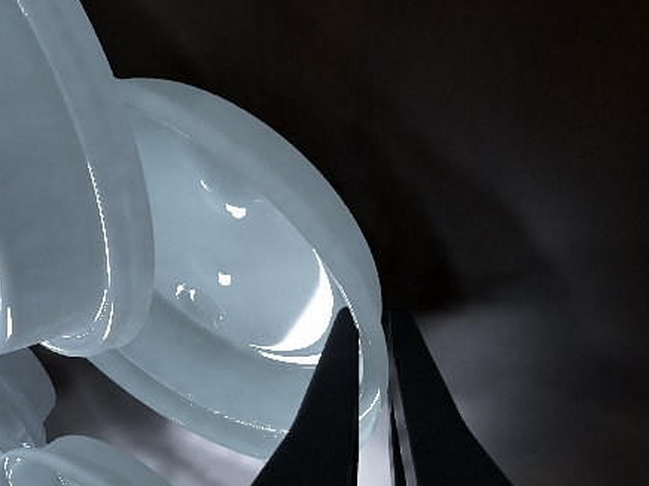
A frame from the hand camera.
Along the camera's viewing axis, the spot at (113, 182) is 9.9cm out.
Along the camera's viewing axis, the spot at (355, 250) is 11.5cm out.
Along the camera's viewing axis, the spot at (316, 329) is 14.0cm out.
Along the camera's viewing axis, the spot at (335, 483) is 8.0cm out.
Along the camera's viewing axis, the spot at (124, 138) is 9.9cm out.
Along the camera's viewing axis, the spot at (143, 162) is 13.3cm out.
